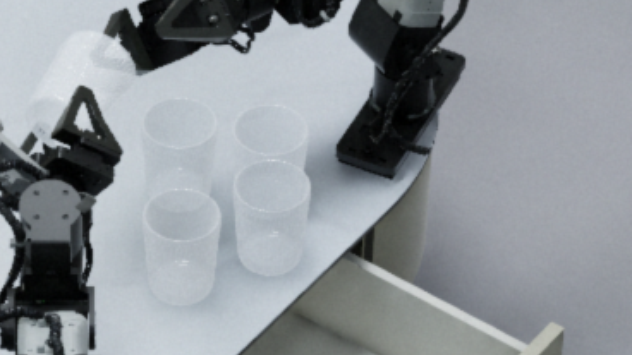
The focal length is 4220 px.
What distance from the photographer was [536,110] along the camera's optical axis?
5.07 meters

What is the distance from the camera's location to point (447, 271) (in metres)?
4.87

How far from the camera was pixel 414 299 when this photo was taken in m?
4.37

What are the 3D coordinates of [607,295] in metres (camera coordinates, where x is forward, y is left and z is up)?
(4.848, -0.335, -0.136)

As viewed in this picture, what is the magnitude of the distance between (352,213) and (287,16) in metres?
0.26

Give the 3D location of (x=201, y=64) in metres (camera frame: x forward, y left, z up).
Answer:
(4.551, 0.123, 0.122)

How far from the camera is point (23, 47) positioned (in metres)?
4.56

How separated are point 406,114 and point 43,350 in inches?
34.41

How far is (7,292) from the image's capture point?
3869 millimetres

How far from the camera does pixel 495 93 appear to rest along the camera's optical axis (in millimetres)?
5093

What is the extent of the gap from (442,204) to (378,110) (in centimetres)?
51.0

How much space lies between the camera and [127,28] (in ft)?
13.69

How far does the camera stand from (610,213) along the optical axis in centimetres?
494.7

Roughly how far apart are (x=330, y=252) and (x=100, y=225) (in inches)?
9.45
